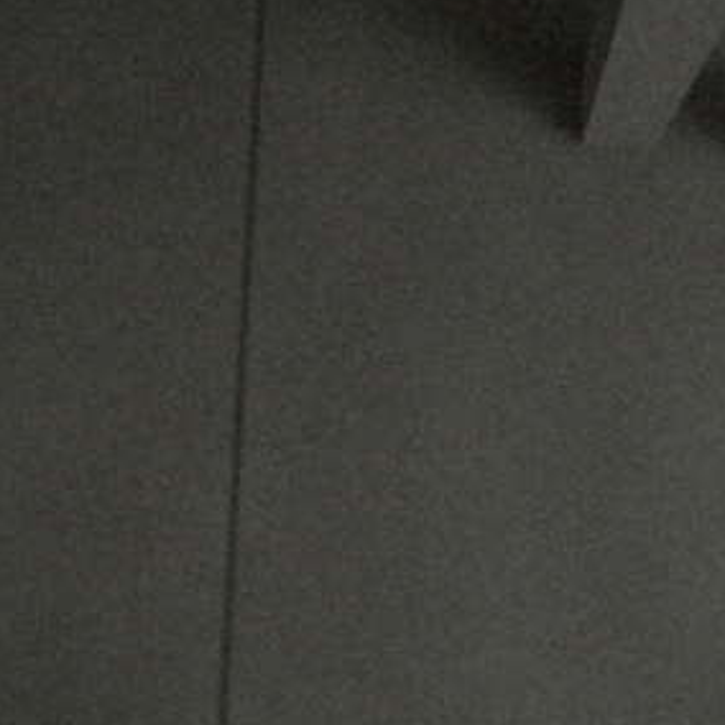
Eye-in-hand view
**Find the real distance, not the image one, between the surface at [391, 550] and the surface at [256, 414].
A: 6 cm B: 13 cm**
B

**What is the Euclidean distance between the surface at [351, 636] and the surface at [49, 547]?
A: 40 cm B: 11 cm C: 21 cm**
C

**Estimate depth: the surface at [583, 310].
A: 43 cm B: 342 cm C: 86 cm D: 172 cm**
C

